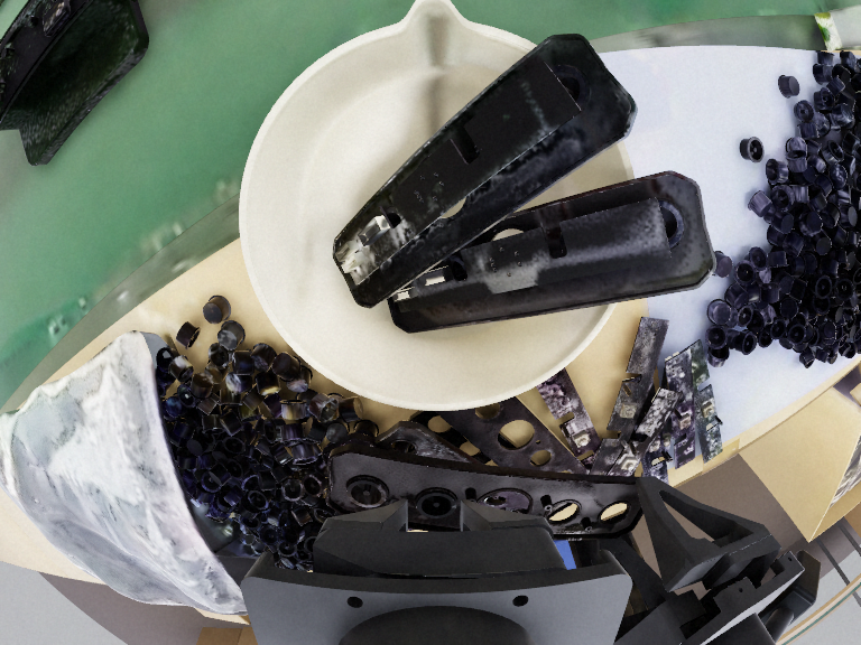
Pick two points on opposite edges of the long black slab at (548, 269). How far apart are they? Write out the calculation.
Actual size: about 5.1 cm
Edge pixels: (535, 206), (558, 312)
Apparent size = sqrt((558 - 535)^2 + (312 - 206)^2) = 108 px
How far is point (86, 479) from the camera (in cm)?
24.9
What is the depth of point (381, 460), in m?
0.178
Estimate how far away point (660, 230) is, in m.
0.130
